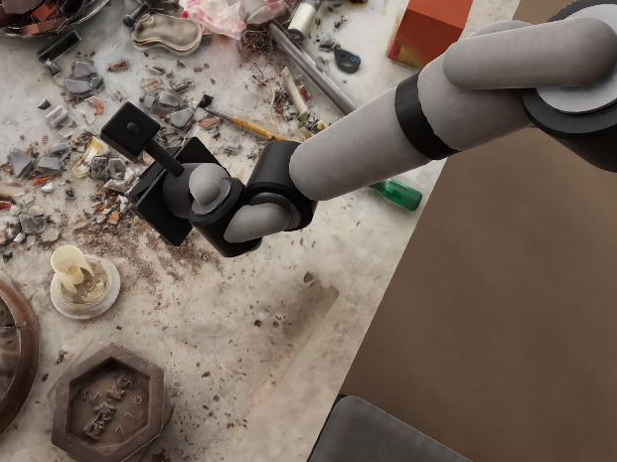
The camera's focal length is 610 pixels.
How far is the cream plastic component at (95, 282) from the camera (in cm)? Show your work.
Physical span ≈ 7.3 cm
Edges: (51, 281), (120, 283)
Span in the image = √((120 - 51)² + (283 - 281)²) = 69 px
Depth = focal length · physical span / span in the image = 610 · 7.3 / 69 = 64.5 cm
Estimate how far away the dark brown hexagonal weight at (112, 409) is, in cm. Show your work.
Physical span ≈ 11.2 cm
Edges: (57, 379), (158, 434)
Span in the image = √((158 - 57)² + (434 - 379)²) = 115 px
Depth = focal length · physical span / span in the image = 610 · 11.2 / 115 = 59.4 cm
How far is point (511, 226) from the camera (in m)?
1.65
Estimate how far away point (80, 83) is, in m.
0.80
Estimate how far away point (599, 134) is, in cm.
30.9
